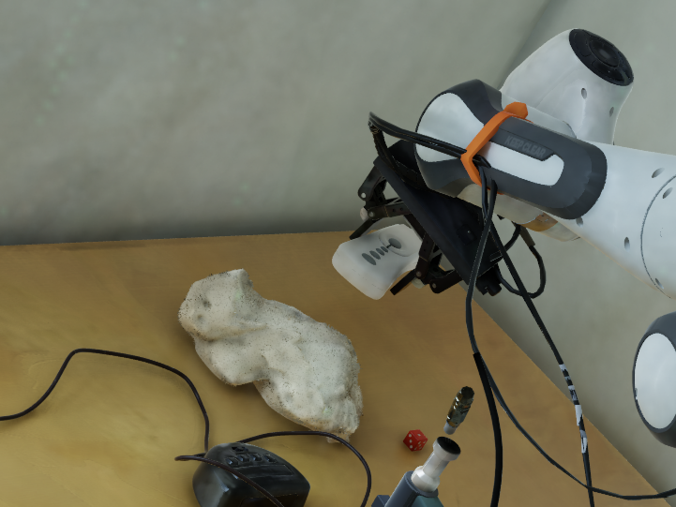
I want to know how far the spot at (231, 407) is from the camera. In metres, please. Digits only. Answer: 2.26
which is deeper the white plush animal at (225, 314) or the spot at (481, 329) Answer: spot at (481, 329)
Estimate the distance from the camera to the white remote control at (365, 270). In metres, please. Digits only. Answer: 2.38
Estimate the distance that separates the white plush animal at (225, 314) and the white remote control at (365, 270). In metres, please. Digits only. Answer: 0.17
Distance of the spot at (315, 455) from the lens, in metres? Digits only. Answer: 2.26
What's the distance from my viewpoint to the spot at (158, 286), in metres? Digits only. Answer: 2.36
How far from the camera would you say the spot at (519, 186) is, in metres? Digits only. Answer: 2.03
